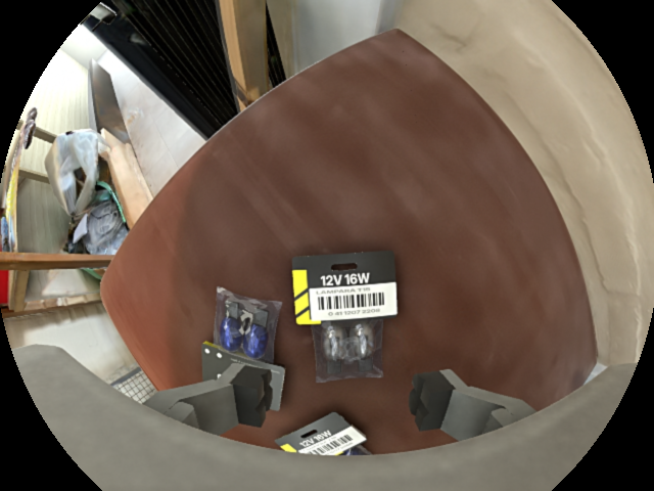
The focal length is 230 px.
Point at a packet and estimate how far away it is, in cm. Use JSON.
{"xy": [345, 318], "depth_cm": 12.5}
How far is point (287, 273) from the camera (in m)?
0.137
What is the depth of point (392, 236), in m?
0.135
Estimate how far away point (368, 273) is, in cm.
12.6
